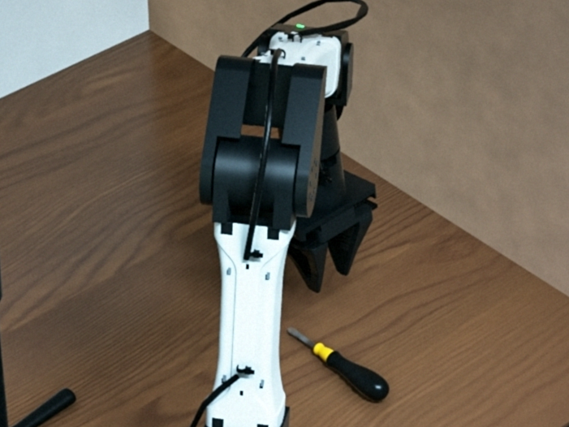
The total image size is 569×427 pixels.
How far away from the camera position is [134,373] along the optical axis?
2.241 metres

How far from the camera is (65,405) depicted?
2.187m

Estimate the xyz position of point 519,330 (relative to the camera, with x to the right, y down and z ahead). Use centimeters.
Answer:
(24.1, 12.0, 229.0)

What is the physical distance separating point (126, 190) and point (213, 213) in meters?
0.659

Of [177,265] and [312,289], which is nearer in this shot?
[312,289]

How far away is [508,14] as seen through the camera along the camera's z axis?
2220 mm

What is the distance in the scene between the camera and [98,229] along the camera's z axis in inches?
95.70

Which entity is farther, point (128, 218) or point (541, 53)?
point (128, 218)

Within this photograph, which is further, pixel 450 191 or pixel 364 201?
pixel 450 191

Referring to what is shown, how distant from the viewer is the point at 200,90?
8.679 ft

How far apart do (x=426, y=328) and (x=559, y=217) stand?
0.177m

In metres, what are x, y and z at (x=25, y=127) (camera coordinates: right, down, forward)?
(-0.300, -0.099, 2.586)

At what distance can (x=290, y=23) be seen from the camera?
251.5 centimetres

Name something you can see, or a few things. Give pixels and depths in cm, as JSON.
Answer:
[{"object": "hammer", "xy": [59, 404], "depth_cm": 218.3}]

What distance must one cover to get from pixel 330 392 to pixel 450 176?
0.317 metres

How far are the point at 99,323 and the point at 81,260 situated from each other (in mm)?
108

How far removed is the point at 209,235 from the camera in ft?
7.940

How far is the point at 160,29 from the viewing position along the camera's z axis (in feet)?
8.968
